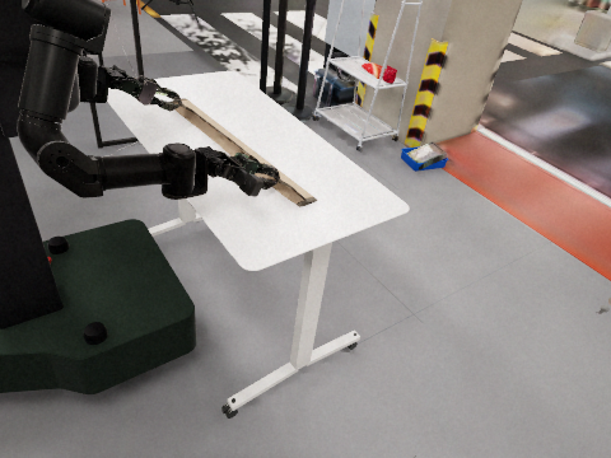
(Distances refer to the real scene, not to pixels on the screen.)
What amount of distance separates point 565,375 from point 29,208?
2130 mm

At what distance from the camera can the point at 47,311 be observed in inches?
62.60

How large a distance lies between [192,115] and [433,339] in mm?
1391

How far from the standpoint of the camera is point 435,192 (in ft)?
10.07

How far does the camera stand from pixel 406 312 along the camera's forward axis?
2195 mm

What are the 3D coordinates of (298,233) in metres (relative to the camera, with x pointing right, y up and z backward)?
(-0.018, -0.012, -1.322)

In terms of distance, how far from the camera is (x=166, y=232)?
97.34 inches

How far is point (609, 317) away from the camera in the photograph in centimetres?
230.1

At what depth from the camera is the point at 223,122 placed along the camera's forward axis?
1.78m

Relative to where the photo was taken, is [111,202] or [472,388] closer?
[472,388]

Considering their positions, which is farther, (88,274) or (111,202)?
(111,202)

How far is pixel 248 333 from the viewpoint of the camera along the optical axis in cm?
201.1

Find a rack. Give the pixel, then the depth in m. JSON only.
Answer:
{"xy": [378, 83], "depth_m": 3.105}

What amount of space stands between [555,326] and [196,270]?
1.77 m

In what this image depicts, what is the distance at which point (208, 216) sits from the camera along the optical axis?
1338mm

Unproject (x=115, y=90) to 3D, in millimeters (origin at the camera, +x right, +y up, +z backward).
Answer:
(-731, 534, -1880)

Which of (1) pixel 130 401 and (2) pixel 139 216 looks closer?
(1) pixel 130 401

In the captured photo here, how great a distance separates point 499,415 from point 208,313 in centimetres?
127.9
